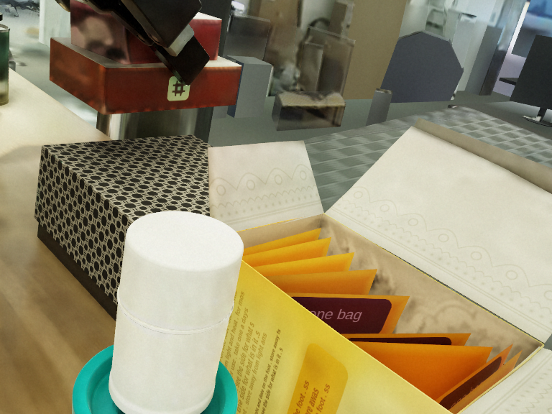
**Question:** What's the distance between the small plain white bottle @ 152,383 and the red box @ 214,88? In centimeters, please. Tell me briefly.
**Answer:** 21.7 cm or so.

**Question:** How far does the camera sit from the red box @ 214,88? In centimeters, please. Tell me briefly.
**Answer:** 33.5 cm from the camera.

**Question:** In this image, which is closer: pixel 190,337 or pixel 248,376? Answer in a sentence.
**Answer:** Pixel 190,337 is the nearer one.

**Question:** Tell me how far into the scene the small plain white bottle @ 152,383 sits, measured from the camera. In centimeters, please. Tell me briefly.
**Answer:** About 15.4 cm from the camera.

**Question:** Need depth of pixel 435,316 from the camera. In centimeters, please. Answer in a sentence.
**Answer:** I'd estimate 23.0 cm.

**Question:** Need depth of pixel 170,364 from the camera. In centimeters, please. Tell me briefly.
**Answer:** Looks like 15.1 cm.

**Question:** Find the distance between pixel 159,232 and the camera. In centimeters, please. Answer in a sentence.
**Answer:** I'd say 15.0 cm.

